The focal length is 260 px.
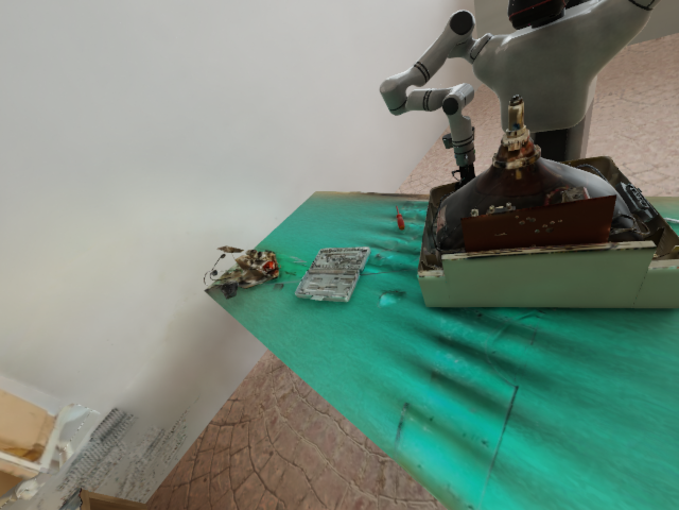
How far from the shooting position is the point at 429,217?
893 millimetres

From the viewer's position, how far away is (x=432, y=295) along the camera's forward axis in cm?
70.5

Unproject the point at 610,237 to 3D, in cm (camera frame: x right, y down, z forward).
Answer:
(56.6, -3.7, 55.0)

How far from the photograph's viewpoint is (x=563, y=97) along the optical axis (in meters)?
0.709

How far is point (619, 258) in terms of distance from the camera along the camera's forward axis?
1.579 ft

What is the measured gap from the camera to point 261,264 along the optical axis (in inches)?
47.48

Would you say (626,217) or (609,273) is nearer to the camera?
(609,273)

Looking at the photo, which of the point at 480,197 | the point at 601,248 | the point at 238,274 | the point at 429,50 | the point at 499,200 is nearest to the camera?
the point at 601,248

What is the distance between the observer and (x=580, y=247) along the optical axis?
1.643 feet

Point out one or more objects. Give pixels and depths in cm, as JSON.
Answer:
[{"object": "brown circuit board", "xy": [561, 224], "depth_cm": 50.9}, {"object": "electronic scrap", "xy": [256, 273], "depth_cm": 122.3}, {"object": "grey socket case", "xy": [331, 286], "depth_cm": 96.2}]

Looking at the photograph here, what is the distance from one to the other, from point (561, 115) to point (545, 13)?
10.16 inches

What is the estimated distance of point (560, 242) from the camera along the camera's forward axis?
0.532 m

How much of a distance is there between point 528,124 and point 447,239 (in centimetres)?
45.7

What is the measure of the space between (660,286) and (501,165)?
14.65 inches

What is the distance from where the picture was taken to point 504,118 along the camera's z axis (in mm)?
832

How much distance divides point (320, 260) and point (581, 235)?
80.1 centimetres

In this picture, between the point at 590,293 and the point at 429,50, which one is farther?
the point at 429,50

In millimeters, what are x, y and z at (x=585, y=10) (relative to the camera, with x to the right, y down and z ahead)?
(582, -579, 624)
